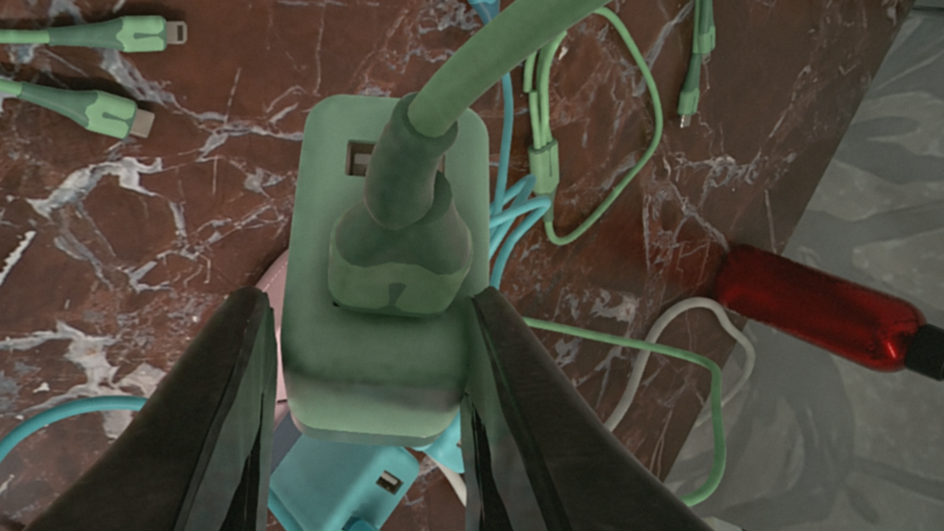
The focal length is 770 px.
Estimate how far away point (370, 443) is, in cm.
12.7
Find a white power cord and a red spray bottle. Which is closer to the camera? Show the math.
White power cord: pixel (735, 388), depth: about 62.2 cm
Red spray bottle: pixel (760, 296), depth: about 50.5 cm
Comparison: 50.5 < 62.2
Closer to the camera: red spray bottle
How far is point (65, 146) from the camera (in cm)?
23.4
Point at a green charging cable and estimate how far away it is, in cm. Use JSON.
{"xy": [536, 152], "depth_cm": 35.2}
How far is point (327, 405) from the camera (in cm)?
10.3
